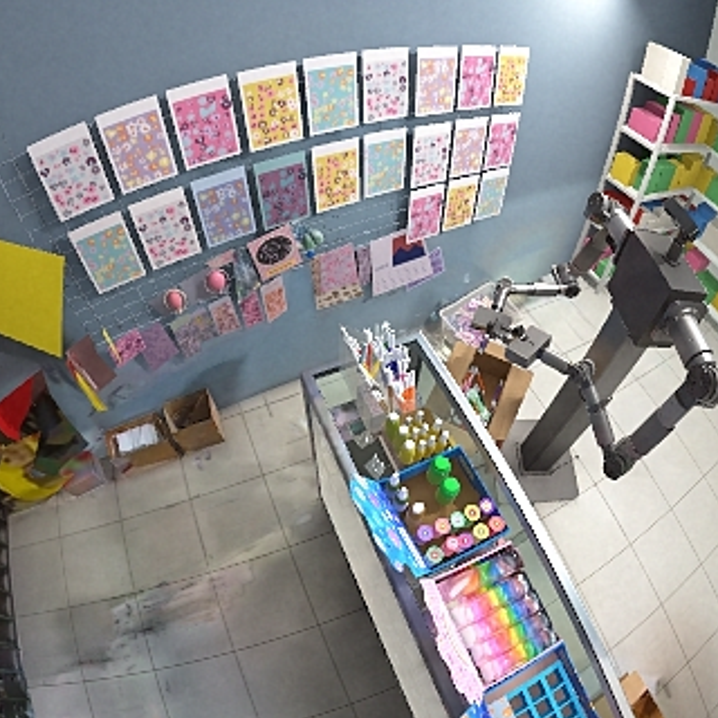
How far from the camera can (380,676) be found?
153.6cm

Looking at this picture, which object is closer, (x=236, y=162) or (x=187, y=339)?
(x=236, y=162)

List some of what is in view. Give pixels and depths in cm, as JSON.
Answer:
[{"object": "blue compartment grid", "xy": [505, 714], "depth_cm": 65.1}, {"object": "clear marker display stand", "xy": [373, 402], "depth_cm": 97.5}, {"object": "carton", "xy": [153, 452], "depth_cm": 200.2}]

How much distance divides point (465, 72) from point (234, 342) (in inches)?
63.50

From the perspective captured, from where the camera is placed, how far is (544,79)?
5.634ft

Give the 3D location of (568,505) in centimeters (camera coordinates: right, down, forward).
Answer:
(114.0, 76.2, 203.8)

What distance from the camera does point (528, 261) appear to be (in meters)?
2.844

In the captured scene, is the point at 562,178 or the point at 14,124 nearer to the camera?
the point at 14,124

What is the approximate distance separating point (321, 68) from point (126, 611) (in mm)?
2447

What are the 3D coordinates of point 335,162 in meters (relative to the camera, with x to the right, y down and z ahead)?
(-0.072, -0.742, 1.518)

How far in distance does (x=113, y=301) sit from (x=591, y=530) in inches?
99.40

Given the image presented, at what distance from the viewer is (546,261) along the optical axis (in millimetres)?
2976

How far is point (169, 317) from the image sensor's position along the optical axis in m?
1.707

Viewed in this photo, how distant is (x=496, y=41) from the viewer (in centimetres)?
145.4

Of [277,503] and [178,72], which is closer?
[178,72]

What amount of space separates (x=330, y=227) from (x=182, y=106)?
0.855 metres

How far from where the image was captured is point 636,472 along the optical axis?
7.035 feet

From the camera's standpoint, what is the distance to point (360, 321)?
240.0 centimetres
